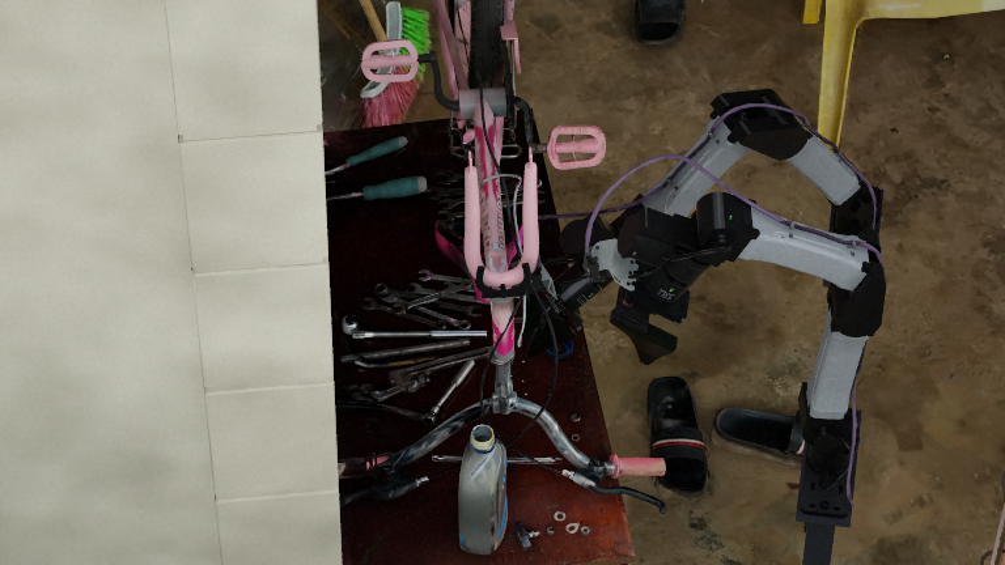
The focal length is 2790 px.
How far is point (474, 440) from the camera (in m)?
3.897
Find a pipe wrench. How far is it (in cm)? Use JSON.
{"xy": [402, 379], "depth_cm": 423.8}
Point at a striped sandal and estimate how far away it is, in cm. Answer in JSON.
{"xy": [668, 413], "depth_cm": 516.5}
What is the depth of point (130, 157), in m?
2.790
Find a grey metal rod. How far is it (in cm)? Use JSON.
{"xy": [399, 352], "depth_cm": 427.7}
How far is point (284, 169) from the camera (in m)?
2.823
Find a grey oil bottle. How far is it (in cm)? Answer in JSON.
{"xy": [488, 487], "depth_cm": 392.7}
